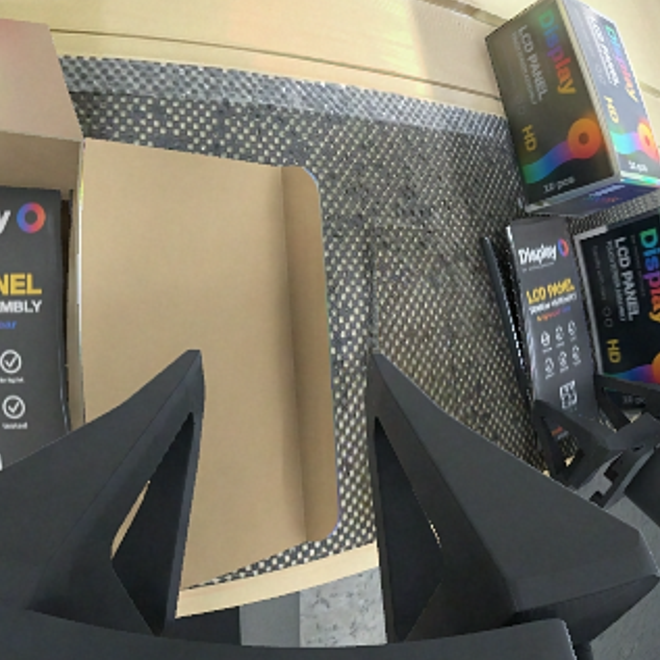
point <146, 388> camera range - 9 cm
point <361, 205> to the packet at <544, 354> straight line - 19 cm
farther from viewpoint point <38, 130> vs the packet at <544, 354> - The packet at <544, 354>
